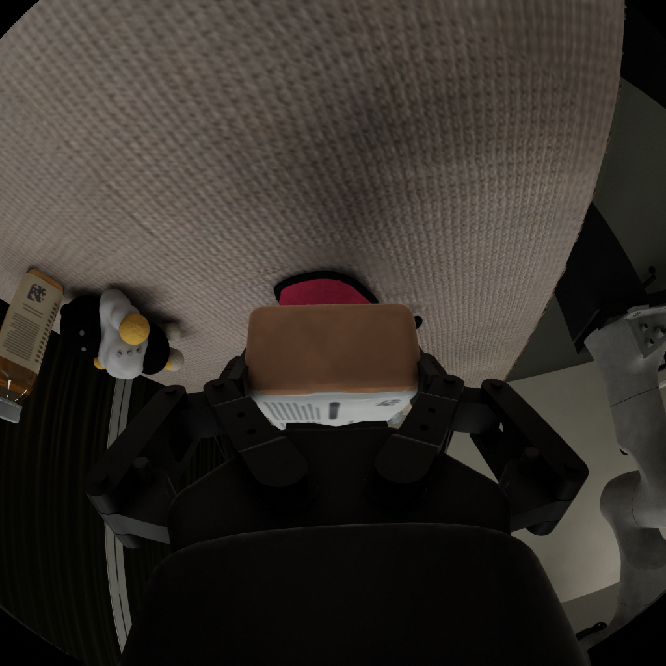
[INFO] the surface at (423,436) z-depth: 7 cm
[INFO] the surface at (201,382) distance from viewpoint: 57 cm
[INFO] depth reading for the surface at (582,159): 15 cm
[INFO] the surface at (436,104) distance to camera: 14 cm
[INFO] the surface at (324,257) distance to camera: 26 cm
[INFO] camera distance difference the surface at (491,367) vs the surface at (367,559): 53 cm
